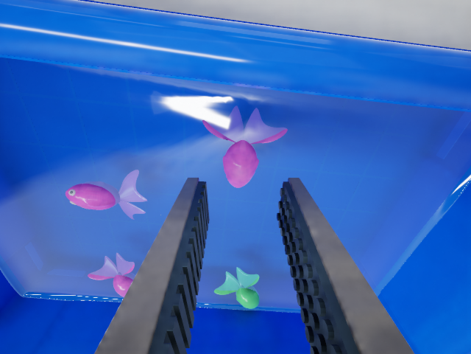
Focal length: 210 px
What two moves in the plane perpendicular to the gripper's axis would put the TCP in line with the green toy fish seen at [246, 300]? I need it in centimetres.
0.5 cm to the right, 10.9 cm down.
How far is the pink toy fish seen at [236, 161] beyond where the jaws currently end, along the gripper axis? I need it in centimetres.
Approximately 2.1 cm.
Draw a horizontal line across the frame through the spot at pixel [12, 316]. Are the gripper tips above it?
Yes.
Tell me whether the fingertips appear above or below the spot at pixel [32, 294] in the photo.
Above.
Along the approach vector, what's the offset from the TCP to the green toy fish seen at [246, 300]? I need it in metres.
Approximately 0.021 m.
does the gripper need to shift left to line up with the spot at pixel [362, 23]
No.
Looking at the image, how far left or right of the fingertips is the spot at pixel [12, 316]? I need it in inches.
6.5 in to the left.
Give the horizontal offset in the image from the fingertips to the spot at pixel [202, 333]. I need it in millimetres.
27 mm to the left.
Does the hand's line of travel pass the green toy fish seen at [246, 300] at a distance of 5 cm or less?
No.
